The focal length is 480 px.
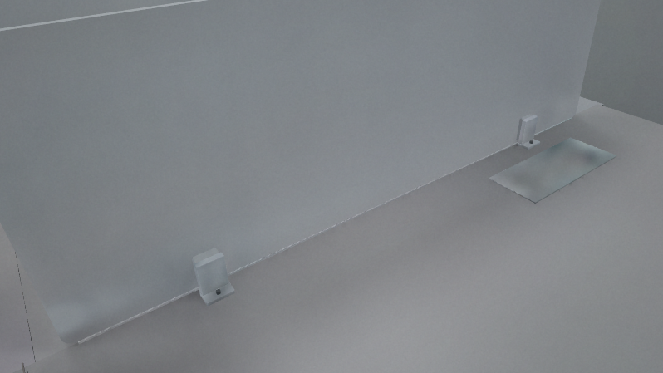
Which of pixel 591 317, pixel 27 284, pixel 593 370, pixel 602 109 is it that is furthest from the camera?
pixel 602 109

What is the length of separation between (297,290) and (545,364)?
254 mm

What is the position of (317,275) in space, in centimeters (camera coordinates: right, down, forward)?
(-1.5, 10.1, 54.9)

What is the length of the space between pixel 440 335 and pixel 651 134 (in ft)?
1.97

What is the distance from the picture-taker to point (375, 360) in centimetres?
45.3

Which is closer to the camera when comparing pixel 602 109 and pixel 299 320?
pixel 299 320

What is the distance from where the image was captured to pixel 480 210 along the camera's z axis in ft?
2.11

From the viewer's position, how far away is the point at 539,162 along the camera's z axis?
2.423 ft

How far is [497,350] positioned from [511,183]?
0.30 m

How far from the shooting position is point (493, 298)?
51.2cm

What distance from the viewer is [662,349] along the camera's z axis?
45.2 centimetres

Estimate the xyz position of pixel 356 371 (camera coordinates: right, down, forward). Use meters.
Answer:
(0.023, 0.169, 0.443)

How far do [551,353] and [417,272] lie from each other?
156 millimetres

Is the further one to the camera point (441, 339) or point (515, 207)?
point (515, 207)

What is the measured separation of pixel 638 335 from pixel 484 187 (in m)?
0.28

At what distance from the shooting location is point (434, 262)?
0.56 m

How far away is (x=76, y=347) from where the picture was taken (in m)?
0.48

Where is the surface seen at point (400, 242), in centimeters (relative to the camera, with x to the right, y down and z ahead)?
(8.5, 6.9, 59.4)

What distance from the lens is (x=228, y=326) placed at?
1.615 feet

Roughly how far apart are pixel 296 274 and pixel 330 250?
56 mm

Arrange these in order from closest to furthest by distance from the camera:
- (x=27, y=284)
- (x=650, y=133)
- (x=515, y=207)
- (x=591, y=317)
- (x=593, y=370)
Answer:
(x=593, y=370), (x=591, y=317), (x=27, y=284), (x=515, y=207), (x=650, y=133)

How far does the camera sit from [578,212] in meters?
0.63

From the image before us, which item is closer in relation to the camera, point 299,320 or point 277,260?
point 299,320
